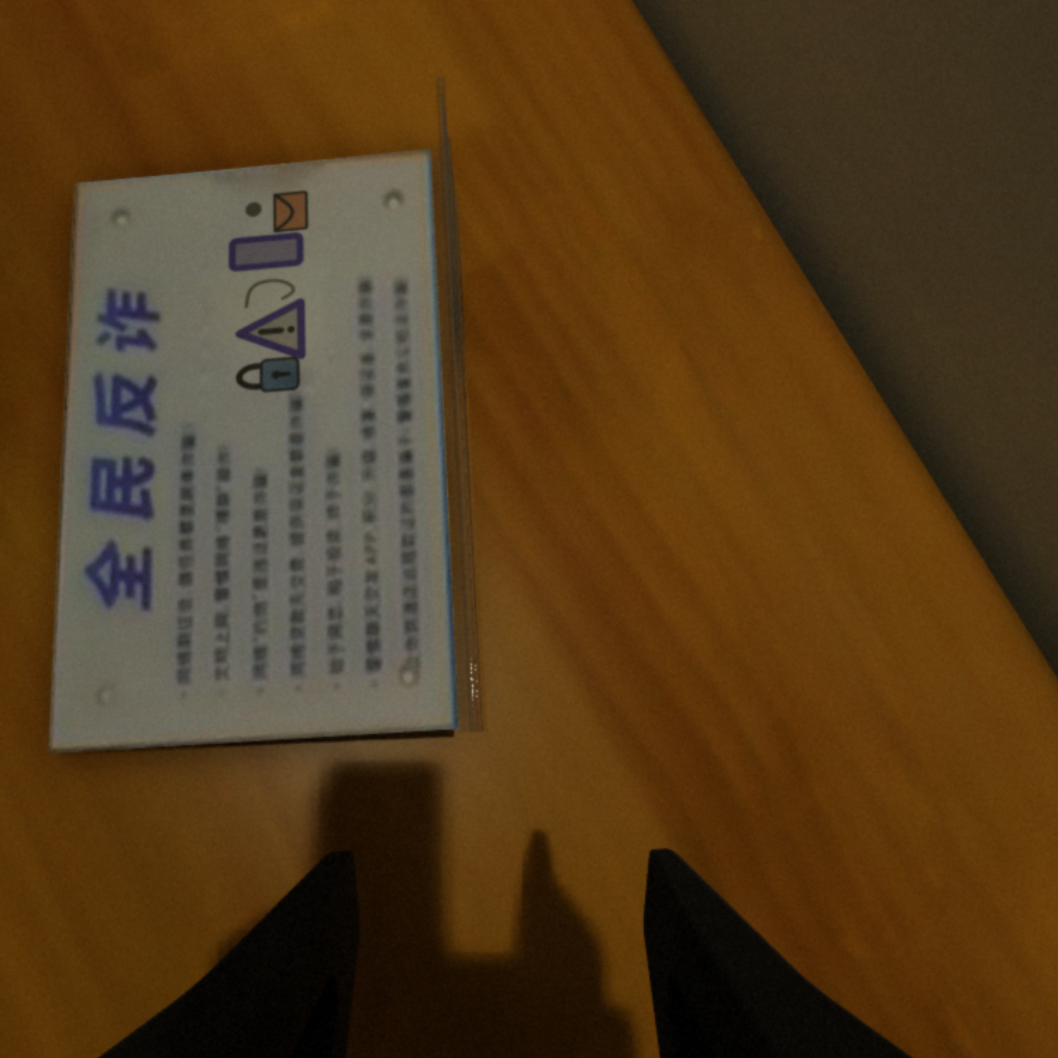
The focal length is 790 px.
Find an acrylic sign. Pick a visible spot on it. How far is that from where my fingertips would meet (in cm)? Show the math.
Where the fingertips would meet: pixel (501, 886), depth ~ 10.6 cm
Acrylic sign: pixel (254, 485), depth ~ 19.5 cm
Forward = object depth - fingertip depth = 19.5 - 10.6 = 8.9 cm
Right of the fingertips ~ -6.0 cm
Down from the fingertips ~ -6.5 cm
Total distance = sqrt(forward**2 + right**2 + down**2) = sqrt(8.9**2 + (-6.0)**2 + (-6.5)**2) = 12.5 cm
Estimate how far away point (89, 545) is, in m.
0.195
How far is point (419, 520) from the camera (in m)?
0.191
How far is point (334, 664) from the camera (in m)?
0.186
